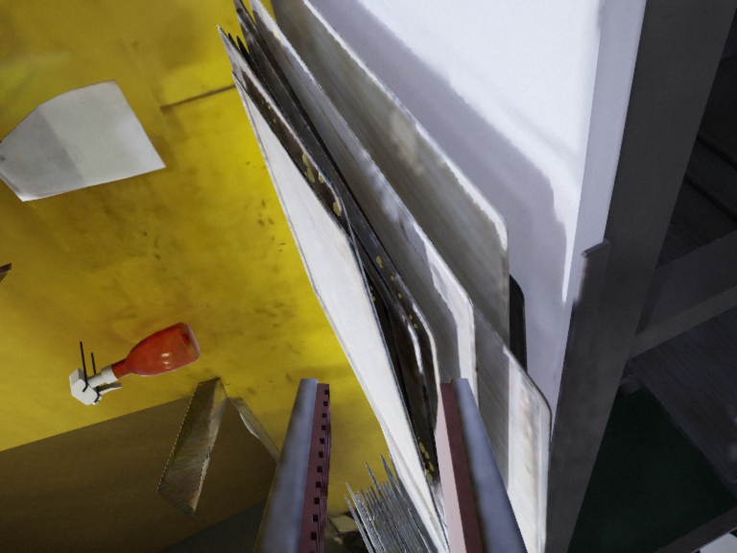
- range delta the red spray bottle at column 165, row 348 minus the baking tray at column 318, row 225: 55.6 cm
- range delta the spot at column 377, row 410 minus the spot at column 495, row 311: 29.3 cm
- range delta the spot at column 718, row 444 minus the spot at column 483, row 489: 67.4 cm
- range delta the spot at column 259, row 64 minus the spot at column 347, row 86: 17.8 cm
